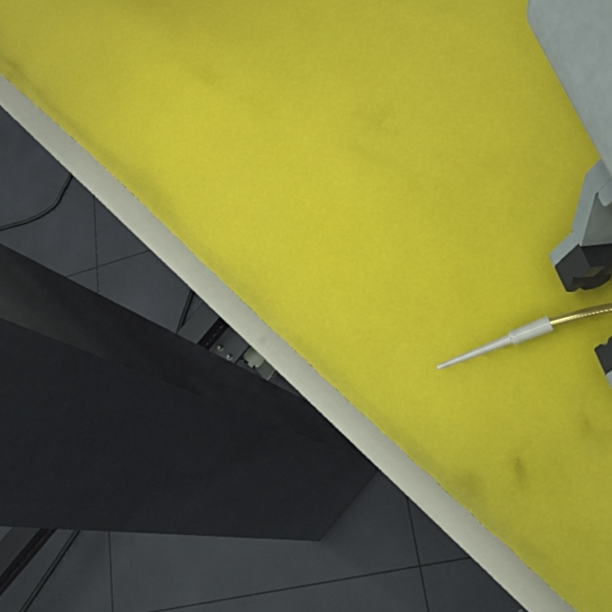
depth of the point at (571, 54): 23.0 cm
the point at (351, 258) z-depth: 31.0 cm
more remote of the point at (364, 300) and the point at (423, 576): the point at (423, 576)
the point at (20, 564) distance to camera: 113.6 cm
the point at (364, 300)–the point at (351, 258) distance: 1.9 cm
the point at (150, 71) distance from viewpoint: 38.1 cm
